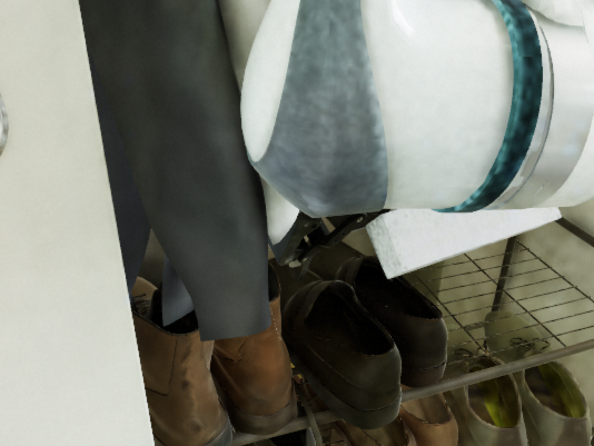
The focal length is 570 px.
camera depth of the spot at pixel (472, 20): 0.23 m
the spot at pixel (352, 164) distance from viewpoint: 0.22 m
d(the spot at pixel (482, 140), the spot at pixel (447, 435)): 0.67 m
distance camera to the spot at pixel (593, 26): 0.24 m
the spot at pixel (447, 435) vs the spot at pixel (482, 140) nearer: the spot at pixel (482, 140)
